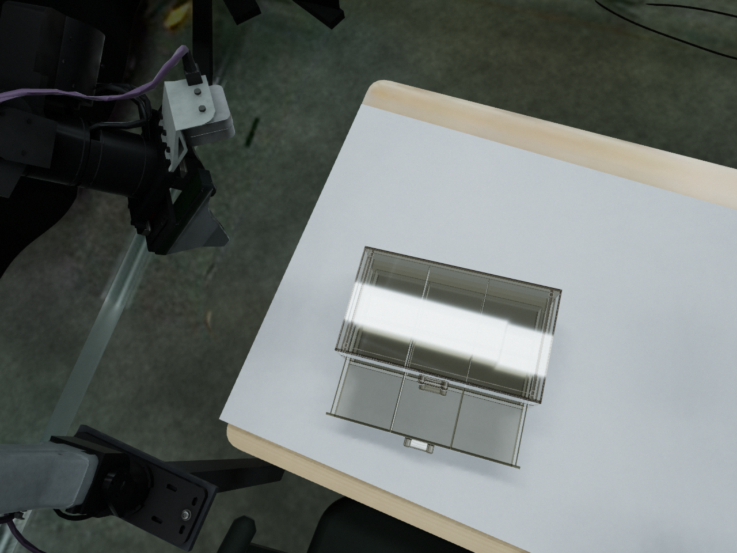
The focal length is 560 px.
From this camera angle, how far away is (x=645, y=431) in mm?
682

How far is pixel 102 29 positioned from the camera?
1682 millimetres

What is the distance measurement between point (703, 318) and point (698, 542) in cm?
26.8

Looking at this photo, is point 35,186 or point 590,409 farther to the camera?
point 35,186

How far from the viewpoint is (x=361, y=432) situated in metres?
0.72

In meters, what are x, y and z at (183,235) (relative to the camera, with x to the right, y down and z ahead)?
(-0.174, -0.039, 0.525)

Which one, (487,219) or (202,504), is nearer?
(202,504)

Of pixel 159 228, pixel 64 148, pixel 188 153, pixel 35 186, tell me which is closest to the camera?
pixel 64 148

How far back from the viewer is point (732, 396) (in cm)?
68.4

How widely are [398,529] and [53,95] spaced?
76.9 centimetres

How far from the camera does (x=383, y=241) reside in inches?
31.24

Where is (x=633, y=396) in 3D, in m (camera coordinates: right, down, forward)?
(0.330, 0.150, 0.696)

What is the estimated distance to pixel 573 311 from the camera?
0.73 m

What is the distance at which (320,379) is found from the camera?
0.74m

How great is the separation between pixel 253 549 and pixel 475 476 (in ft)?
1.07

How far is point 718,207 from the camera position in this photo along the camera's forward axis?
75.6 cm

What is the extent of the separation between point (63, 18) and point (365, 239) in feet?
1.51

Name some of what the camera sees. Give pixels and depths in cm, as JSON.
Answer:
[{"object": "smoky clear drawer box", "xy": [427, 386], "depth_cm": 68.5}]
